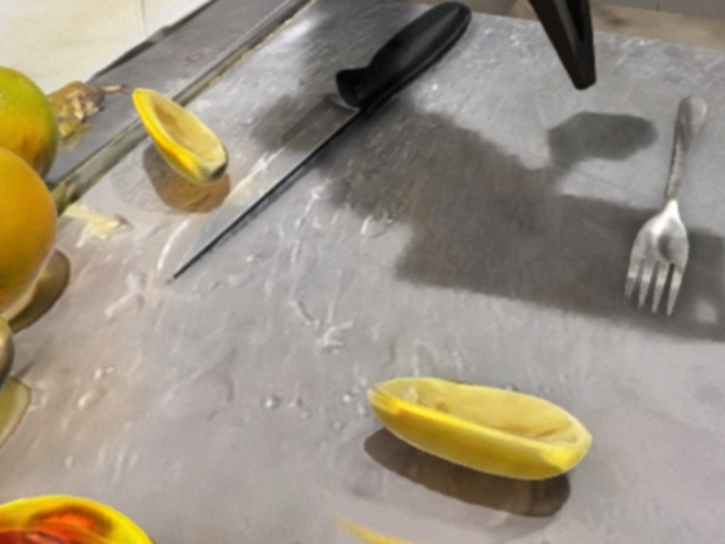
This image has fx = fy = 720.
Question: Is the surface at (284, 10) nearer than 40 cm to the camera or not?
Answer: no

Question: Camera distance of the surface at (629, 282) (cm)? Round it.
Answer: 30 cm

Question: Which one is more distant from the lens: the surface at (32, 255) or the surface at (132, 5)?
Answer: the surface at (132, 5)

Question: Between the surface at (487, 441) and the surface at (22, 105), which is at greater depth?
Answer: the surface at (22, 105)

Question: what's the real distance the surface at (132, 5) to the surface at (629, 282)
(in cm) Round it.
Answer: 56 cm

